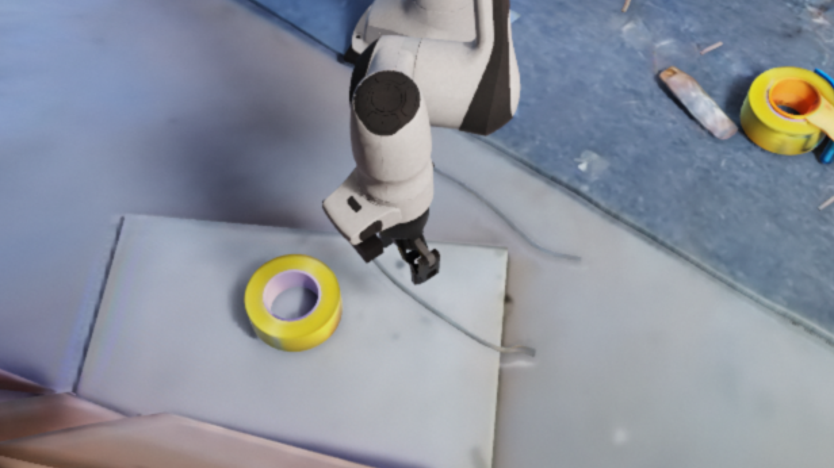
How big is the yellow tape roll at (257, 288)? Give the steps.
True size ≈ 14.2 cm
Edges: (278, 257), (309, 348)
Size in the image = √((309 − 278)² + (348 − 257)²) = 96 px
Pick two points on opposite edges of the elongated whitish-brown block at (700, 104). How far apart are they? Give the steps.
True size ≈ 15.3 cm
Edges: (667, 69), (730, 136)
Size in the image = √((730 − 667)² + (136 − 69)²) = 92 px
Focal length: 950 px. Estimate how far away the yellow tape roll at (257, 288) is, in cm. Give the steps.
Depth = focal length × true size ÷ size in the image = 950 × 14.2 ÷ 96 = 140.5 cm
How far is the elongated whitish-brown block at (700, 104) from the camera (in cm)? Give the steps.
Depth = focal length × true size ÷ size in the image = 950 × 15.3 ÷ 92 = 158.0 cm
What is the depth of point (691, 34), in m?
1.59
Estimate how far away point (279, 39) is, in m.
1.64
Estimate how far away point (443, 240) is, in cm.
144.8
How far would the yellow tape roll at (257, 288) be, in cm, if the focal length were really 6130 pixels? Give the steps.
Depth = focal length × true size ÷ size in the image = 6130 × 14.2 ÷ 96 = 906.7 cm
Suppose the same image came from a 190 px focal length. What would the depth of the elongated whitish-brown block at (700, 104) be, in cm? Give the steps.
Depth = focal length × true size ÷ size in the image = 190 × 15.3 ÷ 92 = 31.6 cm
